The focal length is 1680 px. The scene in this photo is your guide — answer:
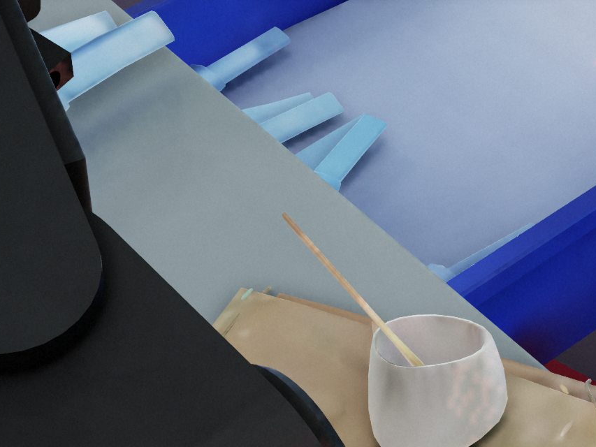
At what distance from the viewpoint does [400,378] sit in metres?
0.60

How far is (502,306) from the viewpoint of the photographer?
1.05 metres

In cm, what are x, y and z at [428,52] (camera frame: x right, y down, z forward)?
(10.1, -13.3, 129.8)

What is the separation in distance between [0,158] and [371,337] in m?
0.30

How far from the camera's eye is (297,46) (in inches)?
52.55

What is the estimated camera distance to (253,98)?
129.4cm

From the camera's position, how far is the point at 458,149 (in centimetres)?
120.5

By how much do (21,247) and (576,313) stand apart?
769 millimetres

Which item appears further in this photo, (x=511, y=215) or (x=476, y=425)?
(x=511, y=215)

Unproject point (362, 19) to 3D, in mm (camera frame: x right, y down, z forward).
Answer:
(52, -164, 1346)

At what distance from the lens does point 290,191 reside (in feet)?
2.49

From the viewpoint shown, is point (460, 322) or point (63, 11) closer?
point (460, 322)

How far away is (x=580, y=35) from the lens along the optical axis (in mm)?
1279

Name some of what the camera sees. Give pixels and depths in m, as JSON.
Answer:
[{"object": "wooden stick", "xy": [309, 244], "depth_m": 0.597}, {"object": "light blue toy leg", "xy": [265, 42], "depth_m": 1.300}]

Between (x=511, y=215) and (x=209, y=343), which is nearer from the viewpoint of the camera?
(x=209, y=343)

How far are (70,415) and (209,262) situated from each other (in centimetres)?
37.5

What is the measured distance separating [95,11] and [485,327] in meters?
0.33

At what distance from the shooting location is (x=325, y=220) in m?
0.74
